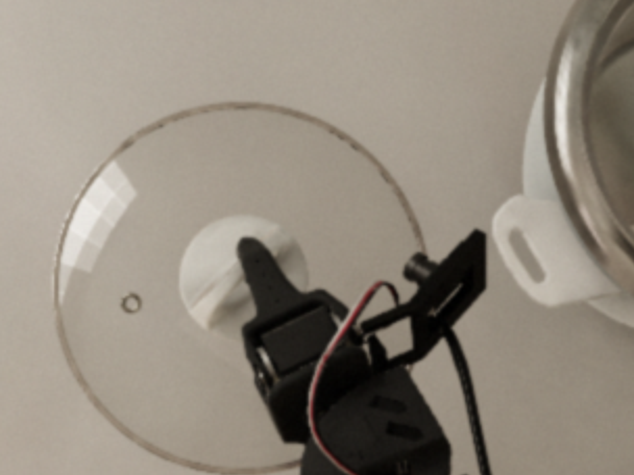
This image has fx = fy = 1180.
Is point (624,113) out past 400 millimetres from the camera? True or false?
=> True.
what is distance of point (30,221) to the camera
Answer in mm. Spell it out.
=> Seven hundred thirty-five millimetres.
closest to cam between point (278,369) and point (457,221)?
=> Point (278,369).
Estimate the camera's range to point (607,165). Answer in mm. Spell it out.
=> Six hundred seventy-six millimetres.
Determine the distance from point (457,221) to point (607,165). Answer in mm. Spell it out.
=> One hundred thirteen millimetres.
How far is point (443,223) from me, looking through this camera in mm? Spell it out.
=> Seven hundred fifty-three millimetres.
